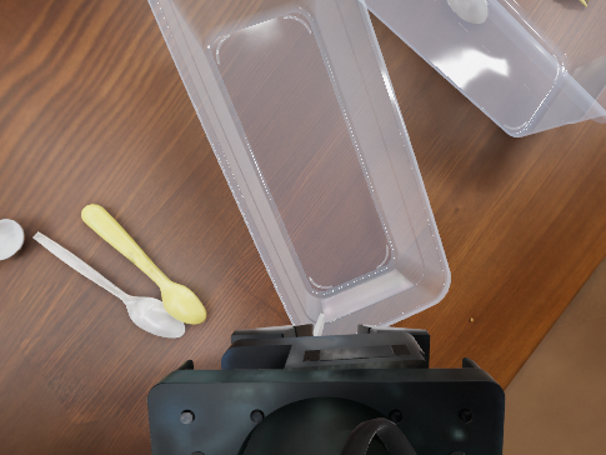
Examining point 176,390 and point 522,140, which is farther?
point 522,140

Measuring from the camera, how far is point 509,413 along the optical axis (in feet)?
0.885

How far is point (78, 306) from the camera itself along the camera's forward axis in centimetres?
30.3

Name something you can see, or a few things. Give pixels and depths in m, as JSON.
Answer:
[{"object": "white spoon", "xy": [0, 241], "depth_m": 0.298}, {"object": "yellow spoon", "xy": [176, 306], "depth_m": 0.284}]

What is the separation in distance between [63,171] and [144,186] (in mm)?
73

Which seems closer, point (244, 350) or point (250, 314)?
point (244, 350)

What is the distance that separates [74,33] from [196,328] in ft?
1.007

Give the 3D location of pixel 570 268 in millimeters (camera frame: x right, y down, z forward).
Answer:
(355, 54, 281)

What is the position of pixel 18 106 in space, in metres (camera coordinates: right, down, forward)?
(-0.259, -0.110, 0.295)

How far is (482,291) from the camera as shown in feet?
0.940

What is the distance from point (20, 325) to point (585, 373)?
0.607 meters

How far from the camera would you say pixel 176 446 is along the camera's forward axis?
0.247 ft

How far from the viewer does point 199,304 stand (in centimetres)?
28.9

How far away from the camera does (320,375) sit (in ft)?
0.233

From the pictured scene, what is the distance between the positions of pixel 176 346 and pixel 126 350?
0.167 ft

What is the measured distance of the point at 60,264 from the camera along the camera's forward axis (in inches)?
11.85

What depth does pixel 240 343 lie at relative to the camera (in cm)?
9.4

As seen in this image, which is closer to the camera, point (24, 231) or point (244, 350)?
point (244, 350)
